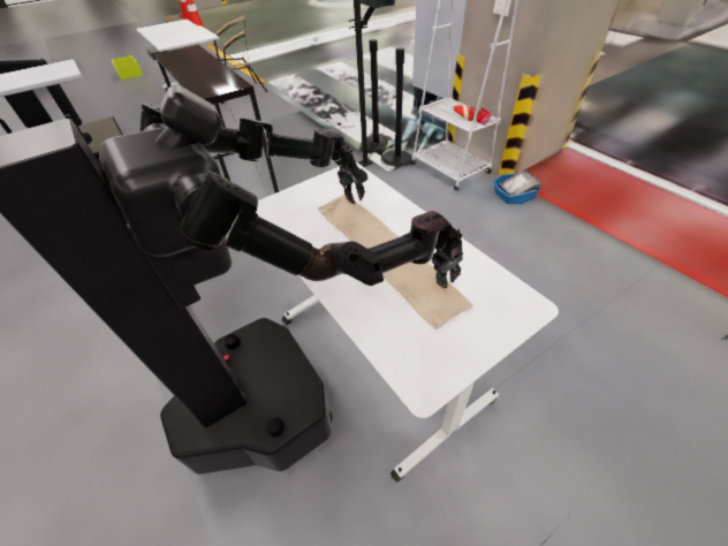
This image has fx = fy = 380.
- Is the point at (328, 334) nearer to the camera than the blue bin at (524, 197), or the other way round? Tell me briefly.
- the point at (328, 334)
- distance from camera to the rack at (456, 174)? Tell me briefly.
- 3.05 m or so.
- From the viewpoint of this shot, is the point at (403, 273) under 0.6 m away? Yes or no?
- no
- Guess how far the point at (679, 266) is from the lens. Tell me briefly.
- Roughly 2.36 m from the viewpoint.
